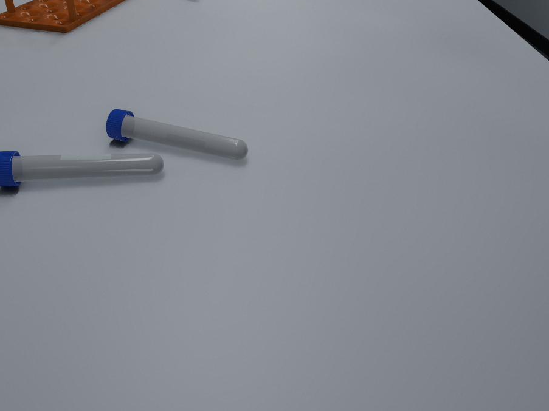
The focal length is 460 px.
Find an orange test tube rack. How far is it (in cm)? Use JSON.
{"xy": [61, 16], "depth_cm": 54.5}
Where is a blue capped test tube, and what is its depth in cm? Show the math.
Position in the image: (127, 167)
Endpoints: (12, 168), (164, 164)
Size in the image = sqrt((164 - 12)^2 + (168 - 164)^2) = 152 px
Physical size: about 9.0 cm
Depth = focal length * physical size / size in the image = 460 * 9.0 / 152 = 27.2 cm
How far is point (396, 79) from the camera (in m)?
0.43
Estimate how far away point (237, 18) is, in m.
0.57
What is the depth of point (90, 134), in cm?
33.6
